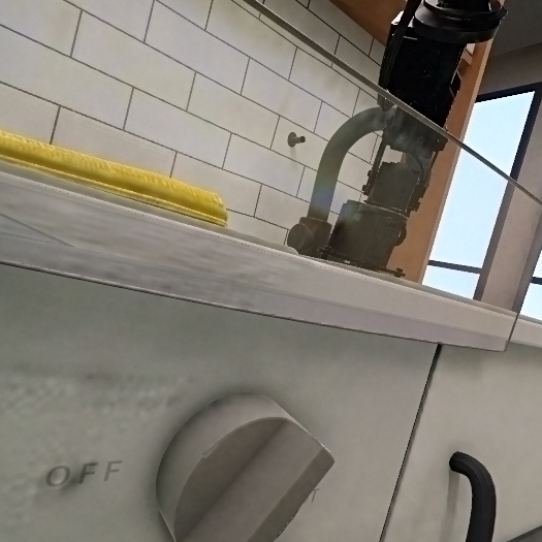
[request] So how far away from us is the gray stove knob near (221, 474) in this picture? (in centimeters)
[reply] ~8.3 centimetres
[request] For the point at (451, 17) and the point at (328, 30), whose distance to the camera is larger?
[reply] the point at (328, 30)
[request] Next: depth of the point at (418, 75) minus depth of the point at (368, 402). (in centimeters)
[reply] ~12.1 centimetres
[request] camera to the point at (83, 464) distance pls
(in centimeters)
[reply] ~7.8 centimetres
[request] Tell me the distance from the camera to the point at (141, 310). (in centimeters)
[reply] ~7.9 centimetres
